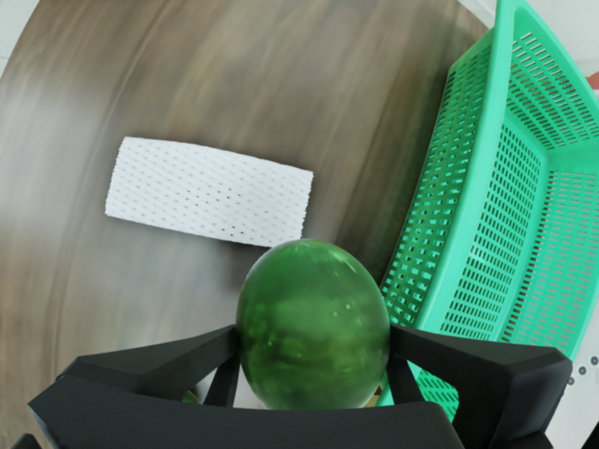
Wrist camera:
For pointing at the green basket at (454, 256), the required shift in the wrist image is up.
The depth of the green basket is 0.144 m.
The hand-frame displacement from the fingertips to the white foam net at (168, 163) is 0.093 m left, 0.072 m up and 0.087 m forward.
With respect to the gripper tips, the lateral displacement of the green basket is 0.074 m right.
